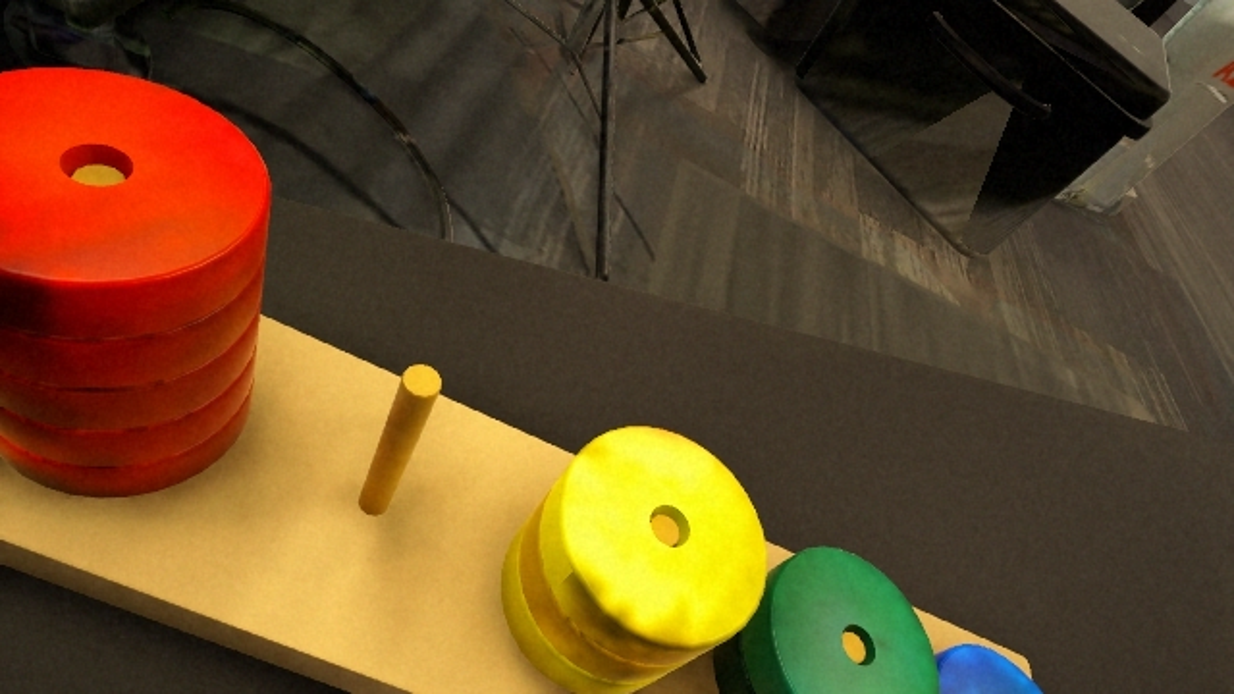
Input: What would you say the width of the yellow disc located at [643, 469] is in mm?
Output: 35
